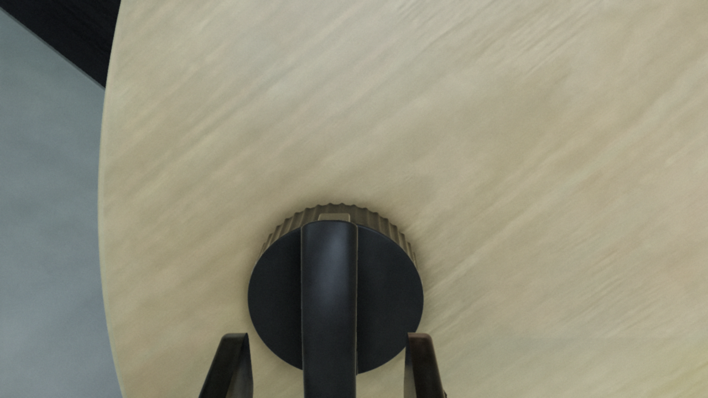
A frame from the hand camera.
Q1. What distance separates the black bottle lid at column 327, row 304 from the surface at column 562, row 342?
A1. 13.2 cm

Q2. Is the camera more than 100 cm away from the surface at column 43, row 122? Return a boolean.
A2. false

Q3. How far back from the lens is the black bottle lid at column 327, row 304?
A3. 13.2 cm

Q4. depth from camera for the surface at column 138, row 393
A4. 21.9 cm

